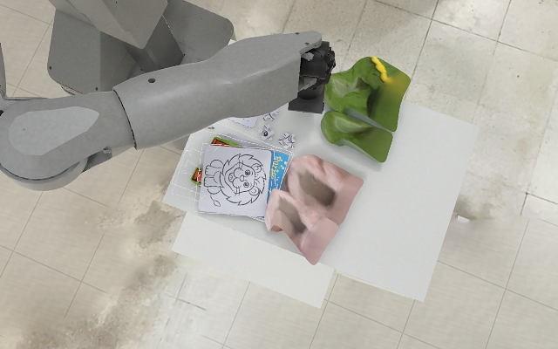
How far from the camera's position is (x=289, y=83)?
77.6 centimetres

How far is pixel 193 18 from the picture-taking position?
5.998 ft

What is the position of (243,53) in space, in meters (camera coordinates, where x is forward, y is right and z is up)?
(0.749, -0.054, 0.183)

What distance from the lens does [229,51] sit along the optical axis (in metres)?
0.754

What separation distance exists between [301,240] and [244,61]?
372mm

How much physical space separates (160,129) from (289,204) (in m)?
0.353

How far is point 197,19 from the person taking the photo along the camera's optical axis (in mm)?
1828

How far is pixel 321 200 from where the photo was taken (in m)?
0.977

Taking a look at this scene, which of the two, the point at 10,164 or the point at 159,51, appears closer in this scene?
the point at 10,164

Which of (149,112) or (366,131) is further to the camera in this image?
(366,131)

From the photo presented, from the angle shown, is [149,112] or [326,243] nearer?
[149,112]

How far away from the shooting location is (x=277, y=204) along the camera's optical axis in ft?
3.136

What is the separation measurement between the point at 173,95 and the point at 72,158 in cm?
15.8

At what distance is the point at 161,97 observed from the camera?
0.681 metres

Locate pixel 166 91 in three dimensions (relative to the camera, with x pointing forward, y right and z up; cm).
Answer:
(68.5, -15.7, 11.6)

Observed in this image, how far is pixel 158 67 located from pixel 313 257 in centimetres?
99.9

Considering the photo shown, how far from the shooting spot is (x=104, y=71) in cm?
165.3
